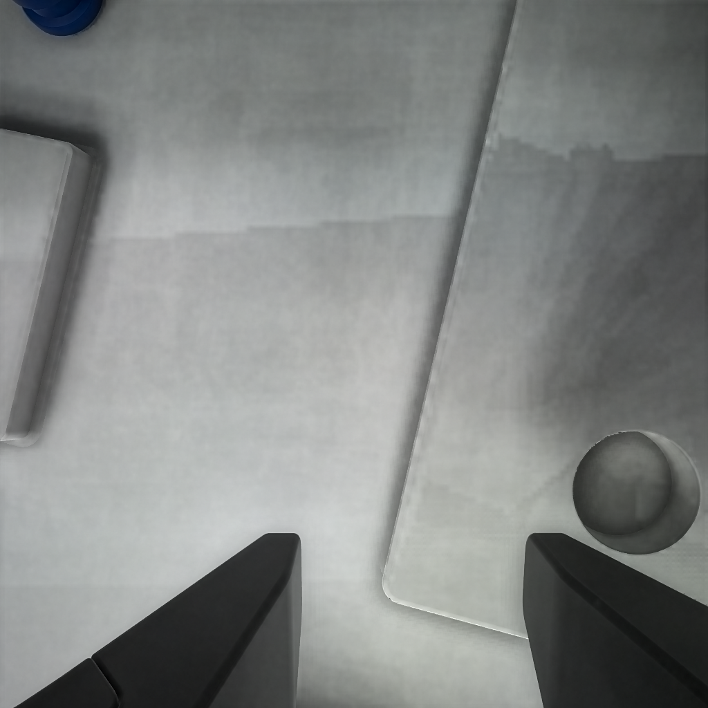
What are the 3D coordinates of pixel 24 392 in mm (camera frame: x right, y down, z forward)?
(-54, 6, 127)

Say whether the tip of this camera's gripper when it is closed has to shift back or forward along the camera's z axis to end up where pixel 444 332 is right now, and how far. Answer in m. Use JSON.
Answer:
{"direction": "forward", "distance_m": 0.020}

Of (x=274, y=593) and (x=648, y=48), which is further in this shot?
(x=648, y=48)

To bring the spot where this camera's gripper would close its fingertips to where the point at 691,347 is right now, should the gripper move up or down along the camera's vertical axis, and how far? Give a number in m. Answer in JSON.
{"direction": "up", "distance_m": 0.027}

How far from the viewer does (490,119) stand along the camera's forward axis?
11.2 cm

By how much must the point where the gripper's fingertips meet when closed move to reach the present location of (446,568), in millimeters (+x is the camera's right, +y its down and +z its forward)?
(6, 4, 19)

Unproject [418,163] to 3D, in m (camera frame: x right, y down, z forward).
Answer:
(0.011, -0.031, 0.127)

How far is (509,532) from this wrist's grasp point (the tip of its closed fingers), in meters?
0.023

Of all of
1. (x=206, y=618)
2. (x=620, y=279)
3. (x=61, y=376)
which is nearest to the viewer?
(x=206, y=618)

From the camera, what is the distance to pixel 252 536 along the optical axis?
12.8 cm

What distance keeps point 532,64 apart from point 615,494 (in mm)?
66

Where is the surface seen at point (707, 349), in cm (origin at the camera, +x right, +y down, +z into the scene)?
(4.9, -0.1, 10.7)

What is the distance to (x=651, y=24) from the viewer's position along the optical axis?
110 millimetres

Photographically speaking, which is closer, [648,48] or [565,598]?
[565,598]

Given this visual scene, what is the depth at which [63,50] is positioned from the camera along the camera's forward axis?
0.135m

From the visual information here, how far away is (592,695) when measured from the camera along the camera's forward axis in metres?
0.068

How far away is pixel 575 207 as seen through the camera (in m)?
0.110

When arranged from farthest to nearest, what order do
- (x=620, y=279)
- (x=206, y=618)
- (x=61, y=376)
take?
1. (x=61, y=376)
2. (x=620, y=279)
3. (x=206, y=618)

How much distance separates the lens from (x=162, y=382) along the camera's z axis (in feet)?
0.428

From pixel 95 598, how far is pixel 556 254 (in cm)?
9.3

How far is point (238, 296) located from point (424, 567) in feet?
0.173

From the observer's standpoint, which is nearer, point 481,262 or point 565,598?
point 565,598

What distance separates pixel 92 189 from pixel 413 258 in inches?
2.21

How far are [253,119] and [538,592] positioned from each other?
0.088 m

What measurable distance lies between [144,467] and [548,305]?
0.232 ft

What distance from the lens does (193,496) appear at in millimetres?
129

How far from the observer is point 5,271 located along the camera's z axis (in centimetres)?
12.6
